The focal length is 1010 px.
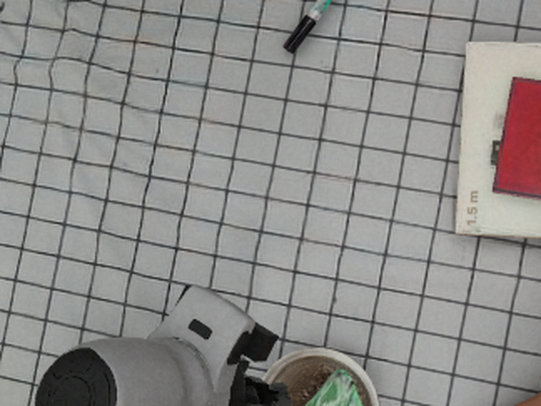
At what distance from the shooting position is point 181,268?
1.155 m

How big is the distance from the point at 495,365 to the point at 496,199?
0.583 ft

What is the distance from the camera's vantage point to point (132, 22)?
3.892 ft

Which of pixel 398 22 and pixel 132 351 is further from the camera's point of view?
pixel 398 22

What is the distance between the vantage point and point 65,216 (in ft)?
3.905

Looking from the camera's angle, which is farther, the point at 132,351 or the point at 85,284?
the point at 85,284

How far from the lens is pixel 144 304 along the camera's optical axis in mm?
1162

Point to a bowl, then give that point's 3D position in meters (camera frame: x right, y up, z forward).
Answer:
(289, 361), at (0.020, -0.168, 1.067)

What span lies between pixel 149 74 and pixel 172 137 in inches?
3.17

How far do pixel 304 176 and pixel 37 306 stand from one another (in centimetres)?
35.3

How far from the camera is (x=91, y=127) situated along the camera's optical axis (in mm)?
1190

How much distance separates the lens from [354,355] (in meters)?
1.104

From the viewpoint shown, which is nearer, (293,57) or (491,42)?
(491,42)

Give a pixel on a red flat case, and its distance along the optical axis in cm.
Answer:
(528,161), 102.6 cm

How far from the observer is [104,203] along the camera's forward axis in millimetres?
1180

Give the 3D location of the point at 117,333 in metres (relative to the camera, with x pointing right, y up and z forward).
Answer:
(-0.177, -0.151, 1.167)

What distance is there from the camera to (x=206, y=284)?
3.762ft

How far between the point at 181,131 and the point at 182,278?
0.169 meters

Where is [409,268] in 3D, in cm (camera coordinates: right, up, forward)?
(15.2, -7.1, 109.6)
